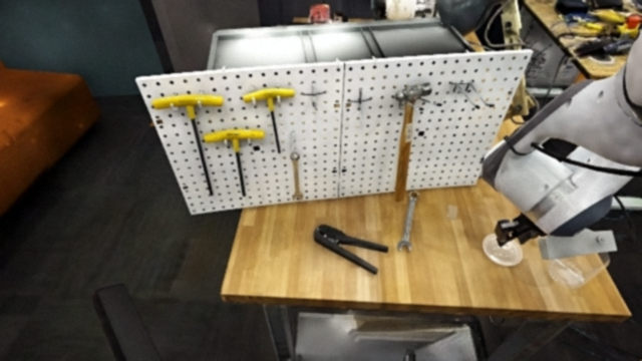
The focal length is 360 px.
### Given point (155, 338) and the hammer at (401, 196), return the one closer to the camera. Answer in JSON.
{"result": "hammer at (401, 196)"}

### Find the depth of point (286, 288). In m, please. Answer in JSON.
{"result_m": 0.824}

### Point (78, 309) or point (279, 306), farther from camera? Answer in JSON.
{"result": "point (78, 309)"}

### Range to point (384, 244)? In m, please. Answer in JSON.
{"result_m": 0.906}

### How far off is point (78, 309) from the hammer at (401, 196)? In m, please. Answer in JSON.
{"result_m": 1.504}

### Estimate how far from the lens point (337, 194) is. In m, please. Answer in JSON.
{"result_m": 0.999}

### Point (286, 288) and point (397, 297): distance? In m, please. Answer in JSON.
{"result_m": 0.254}

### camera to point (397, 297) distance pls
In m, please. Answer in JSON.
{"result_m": 0.808}

